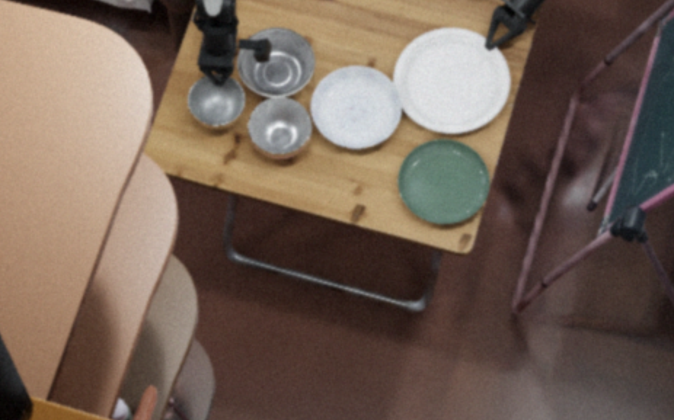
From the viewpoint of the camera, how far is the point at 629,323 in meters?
5.11

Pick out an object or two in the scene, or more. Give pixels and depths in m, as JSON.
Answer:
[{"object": "green plate", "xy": [450, 188], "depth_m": 4.493}, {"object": "small metal bowl", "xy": [213, 106], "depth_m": 4.563}, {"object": "large white plate", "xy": [456, 83], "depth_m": 4.586}]

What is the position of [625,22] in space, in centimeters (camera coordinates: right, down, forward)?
(68.0, -44.3, 539.6)

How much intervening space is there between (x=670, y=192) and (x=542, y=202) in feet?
2.99

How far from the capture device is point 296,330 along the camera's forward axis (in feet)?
16.80

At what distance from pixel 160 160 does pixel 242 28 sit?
13.04 inches

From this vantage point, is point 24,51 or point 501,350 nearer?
point 24,51

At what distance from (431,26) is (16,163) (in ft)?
5.51

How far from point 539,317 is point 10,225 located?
2.24 metres

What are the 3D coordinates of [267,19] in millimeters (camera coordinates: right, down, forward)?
(-142, -388, 4649)

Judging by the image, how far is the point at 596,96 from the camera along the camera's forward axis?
532.4 cm

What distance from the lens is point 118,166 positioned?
310.3cm

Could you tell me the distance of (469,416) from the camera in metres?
5.04

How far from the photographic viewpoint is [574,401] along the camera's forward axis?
5044 millimetres

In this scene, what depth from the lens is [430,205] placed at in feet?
14.70

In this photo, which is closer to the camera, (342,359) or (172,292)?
(172,292)

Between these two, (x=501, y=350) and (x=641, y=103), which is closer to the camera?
(x=641, y=103)

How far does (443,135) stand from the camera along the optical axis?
4544 mm
